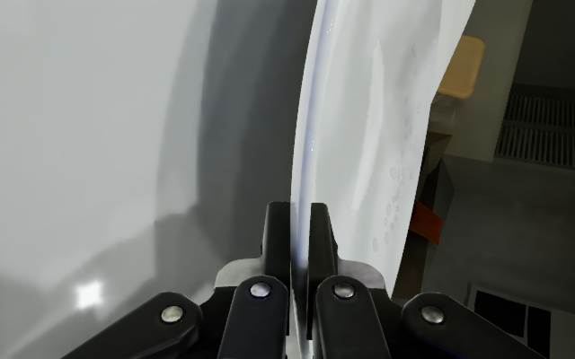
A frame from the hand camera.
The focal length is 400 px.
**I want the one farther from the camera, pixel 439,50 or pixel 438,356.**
pixel 439,50

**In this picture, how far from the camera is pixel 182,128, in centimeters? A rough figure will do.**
12 centimetres

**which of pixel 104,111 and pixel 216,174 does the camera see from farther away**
pixel 216,174

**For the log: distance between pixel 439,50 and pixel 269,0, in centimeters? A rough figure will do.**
45 centimetres

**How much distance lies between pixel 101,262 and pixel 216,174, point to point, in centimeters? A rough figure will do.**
5 centimetres

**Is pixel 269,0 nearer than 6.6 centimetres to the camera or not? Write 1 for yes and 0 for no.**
0

